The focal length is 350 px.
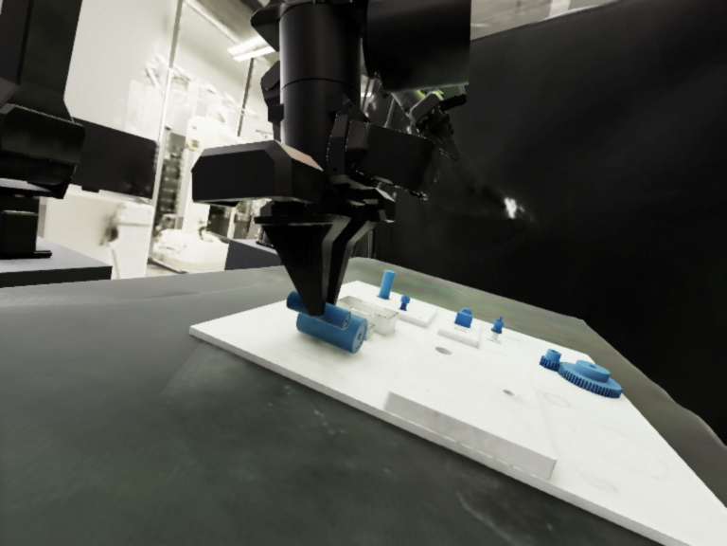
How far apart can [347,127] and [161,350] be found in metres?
0.200

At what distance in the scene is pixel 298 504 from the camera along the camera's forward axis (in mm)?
151

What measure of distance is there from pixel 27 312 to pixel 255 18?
264 millimetres

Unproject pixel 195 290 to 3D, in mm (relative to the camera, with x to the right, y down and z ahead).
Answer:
(-187, 19, 387)

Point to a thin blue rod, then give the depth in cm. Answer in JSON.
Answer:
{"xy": [341, 318], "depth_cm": 24.8}

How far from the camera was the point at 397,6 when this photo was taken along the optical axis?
0.205 m

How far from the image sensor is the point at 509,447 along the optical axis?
207mm

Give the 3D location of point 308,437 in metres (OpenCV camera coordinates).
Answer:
(-0.031, 0.092, 0.195)

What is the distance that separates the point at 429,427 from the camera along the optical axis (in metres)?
0.222

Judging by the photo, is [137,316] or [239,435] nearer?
[239,435]

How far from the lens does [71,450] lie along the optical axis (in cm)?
14.9

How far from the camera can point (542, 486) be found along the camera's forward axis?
7.88 inches

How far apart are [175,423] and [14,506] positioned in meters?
0.064

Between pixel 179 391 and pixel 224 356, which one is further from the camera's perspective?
pixel 224 356

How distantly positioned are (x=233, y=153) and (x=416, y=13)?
0.444 ft

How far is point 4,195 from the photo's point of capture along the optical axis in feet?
1.072

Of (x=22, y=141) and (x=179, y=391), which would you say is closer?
(x=179, y=391)

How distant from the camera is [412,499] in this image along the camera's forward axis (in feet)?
0.559
